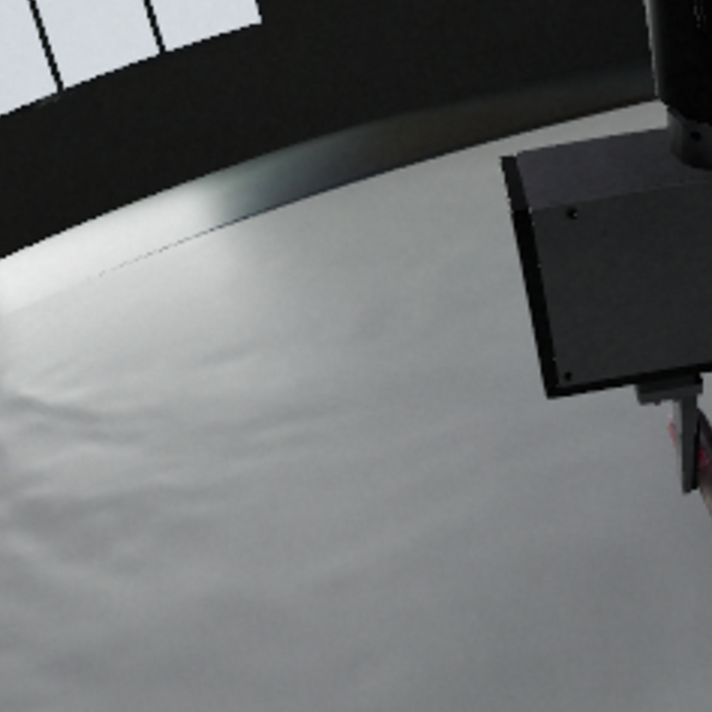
Would the surface at column 386, row 605 be more than 60 cm from the camera in this shot? no
Which lies at the greater depth: the surface at column 458, row 371 or the surface at column 109, row 557? the surface at column 458, row 371
Distance from the surface at column 13, row 380 to the surface at column 431, row 340? ~60.6 cm
Could you estimate how far the surface at column 596, row 124 is from the camera? ~149.4 cm
